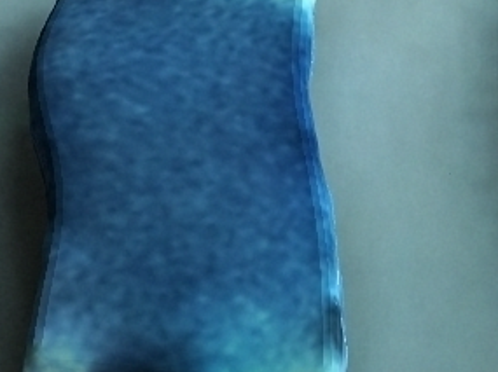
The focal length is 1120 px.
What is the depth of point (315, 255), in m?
0.218
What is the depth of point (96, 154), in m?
0.237
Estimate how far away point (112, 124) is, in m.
0.242
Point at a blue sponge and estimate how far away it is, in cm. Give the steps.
Pixel: (180, 318)
Edges: (47, 204), (333, 210)
Span in the image = √((333 - 47)² + (210 - 204)²) = 286 px
Actual span ≈ 5.9 cm
Distance = focal length · actual span / span in the image = 1120 · 5.9 / 286 = 23.1 cm
